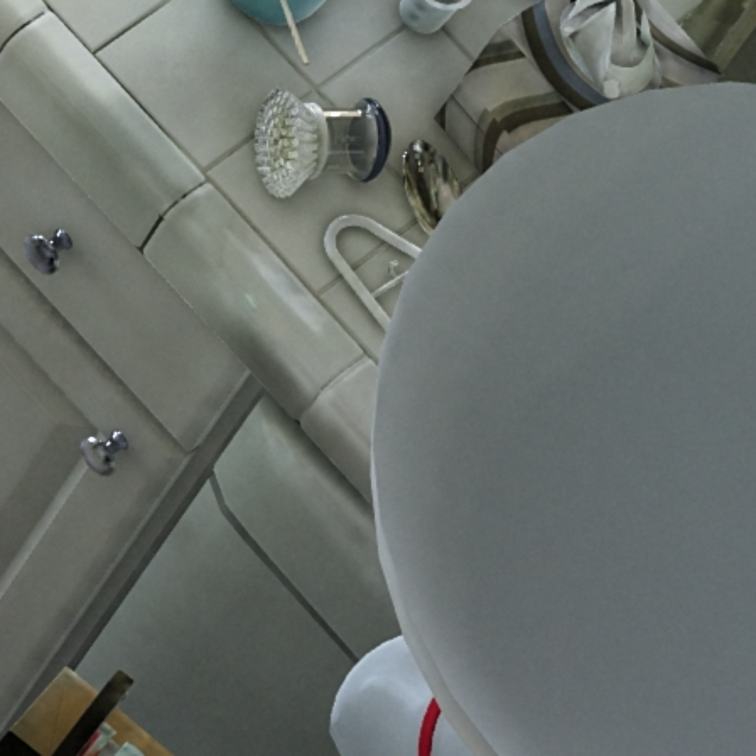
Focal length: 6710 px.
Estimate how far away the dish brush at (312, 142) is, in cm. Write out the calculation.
Physical size ≈ 9.1 cm
Opposite edges: (258, 142), (391, 142)
Size in the image = 391 − 258 = 133 px
Depth = focal length × physical size ÷ size in the image = 6710 × 9.1 ÷ 133 = 459.1 cm
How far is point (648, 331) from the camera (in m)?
2.524
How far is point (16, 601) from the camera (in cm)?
484.3
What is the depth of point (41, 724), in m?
4.287
